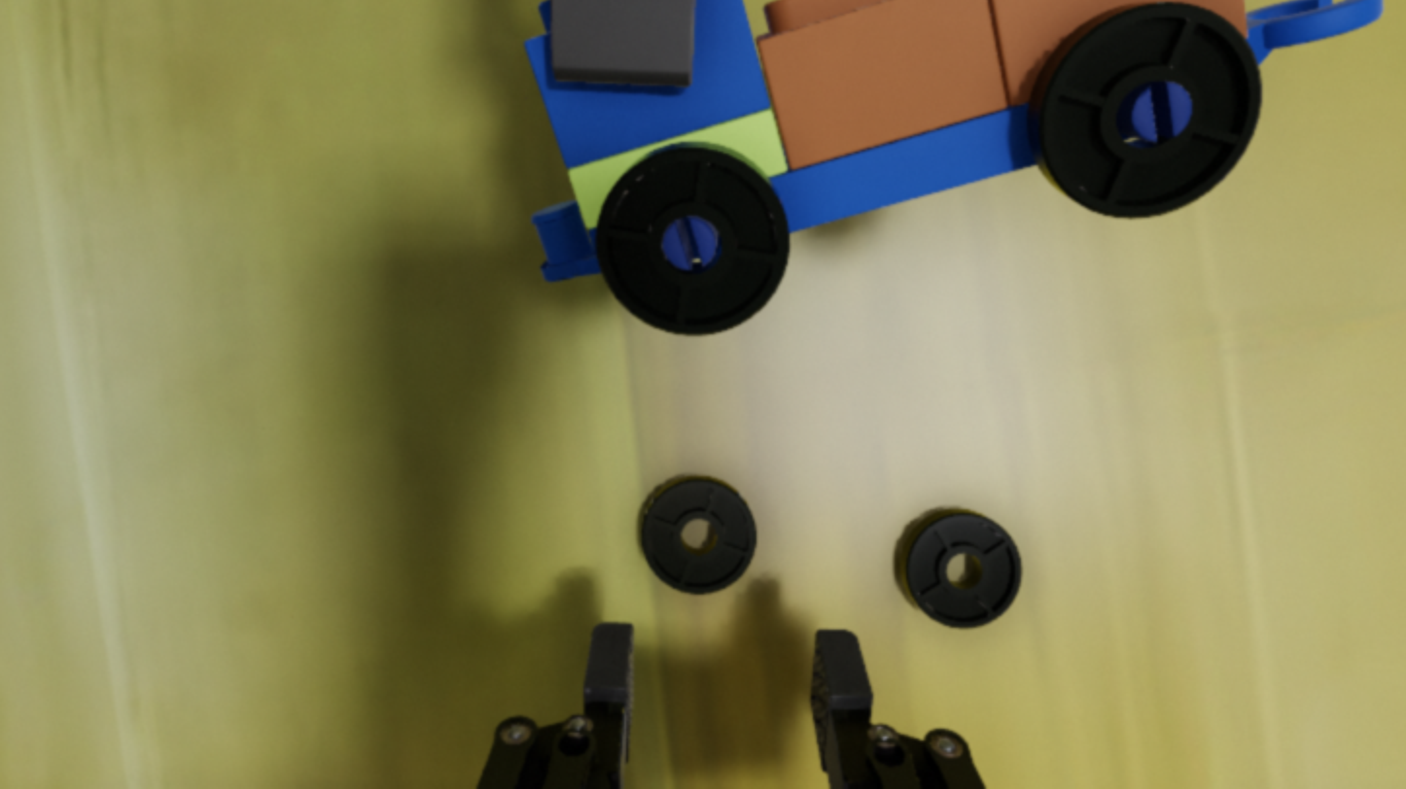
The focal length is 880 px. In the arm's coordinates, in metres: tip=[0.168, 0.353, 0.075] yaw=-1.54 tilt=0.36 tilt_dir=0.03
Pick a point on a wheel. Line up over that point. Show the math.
Wheel: at (681, 556)
Spot straight below the gripper: (716, 612)
Error right in the image ≈ -0.009 m
Error up in the image ≈ 0.014 m
Image right, in the arm's axes = (cos(yaw), sin(yaw)) = (cos(-1.54), sin(-1.54)) = (0.031, -1.000)
Image up, in the arm's axes = (-sin(yaw), cos(yaw)) = (1.000, 0.031)
Move = error right × image right + error up × image up = -0.009 × (0.031, -1.000) + 0.014 × (1.000, 0.031) = (0.014, 0.009) m
New position = tip + move = (0.168, 0.353) + (0.014, 0.009) = (0.182, 0.362) m
Distance to move = √(0.014² + 0.009²) = 0.017 m
Lined up before moving (within 0.02 m)? 0.017 < 0.02, so yes
